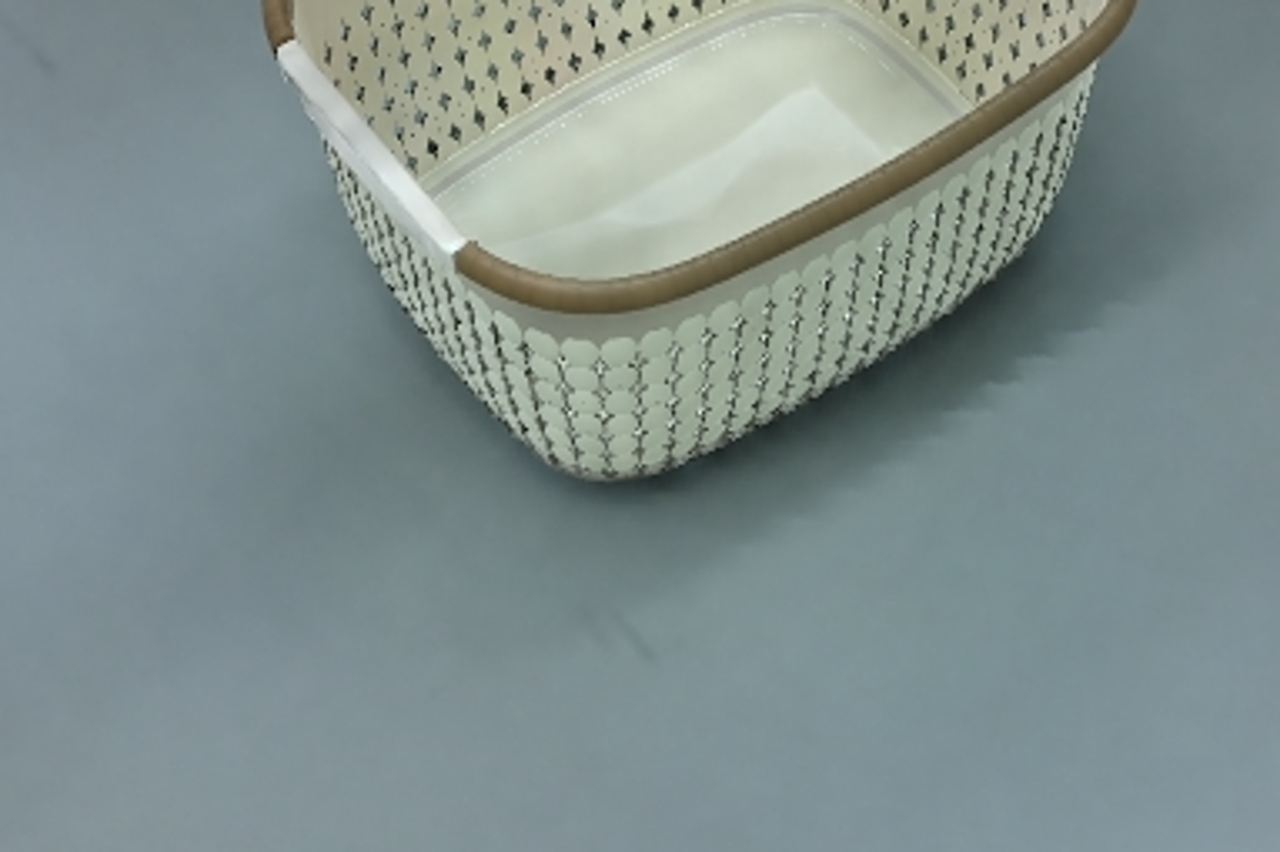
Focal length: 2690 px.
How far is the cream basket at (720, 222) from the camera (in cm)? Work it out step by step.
Actual size ≈ 27.8 cm
Edge pixels: (327, 157), (1072, 157)
Size in pixels = 1072 − 327 = 745 px
Depth = focal length × actual size / size in pixels = 2690 × 27.8 / 745 = 100.4 cm
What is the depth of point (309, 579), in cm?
100.6
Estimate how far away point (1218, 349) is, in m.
1.066
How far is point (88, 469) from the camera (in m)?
1.032
